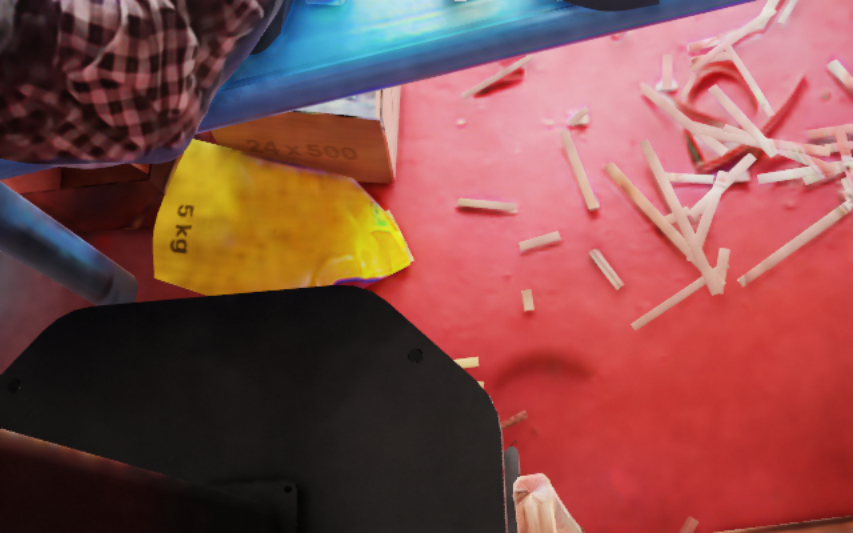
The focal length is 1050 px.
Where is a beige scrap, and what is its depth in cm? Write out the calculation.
Position in the image: (605, 271)
Edge pixels: (592, 250), (620, 287)
Apparent size = √((620 - 592)² + (287 - 250)²) = 46 px
Real size ≈ 5.2 cm
Distance = focal length · real size / apparent size = 1050 · 5.2 / 46 = 118.7 cm
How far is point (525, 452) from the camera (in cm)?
112.0
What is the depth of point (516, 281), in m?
1.180
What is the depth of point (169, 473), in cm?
91.6
